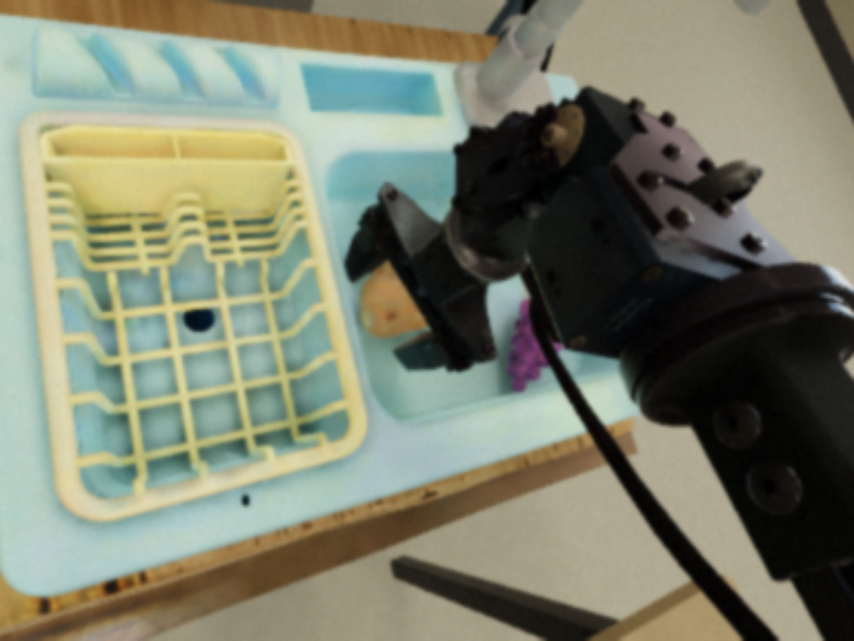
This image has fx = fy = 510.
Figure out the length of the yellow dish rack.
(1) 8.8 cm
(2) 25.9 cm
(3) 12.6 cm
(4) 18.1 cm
(4) 18.1 cm
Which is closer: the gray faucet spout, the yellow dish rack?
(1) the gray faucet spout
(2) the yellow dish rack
(2) the yellow dish rack
